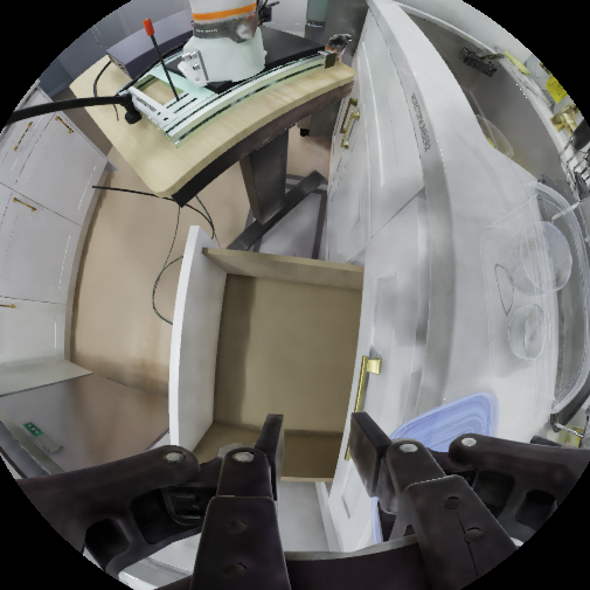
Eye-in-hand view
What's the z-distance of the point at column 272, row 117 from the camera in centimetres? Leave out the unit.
37.8
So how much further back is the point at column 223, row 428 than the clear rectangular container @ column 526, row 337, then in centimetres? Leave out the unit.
46.4
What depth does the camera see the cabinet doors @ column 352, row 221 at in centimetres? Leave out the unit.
56.2
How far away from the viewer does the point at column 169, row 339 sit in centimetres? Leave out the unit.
102.0
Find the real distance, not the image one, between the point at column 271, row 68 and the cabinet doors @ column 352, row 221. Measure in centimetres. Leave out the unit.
42.8
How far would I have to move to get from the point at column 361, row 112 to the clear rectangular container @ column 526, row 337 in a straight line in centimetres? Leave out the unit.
61.2
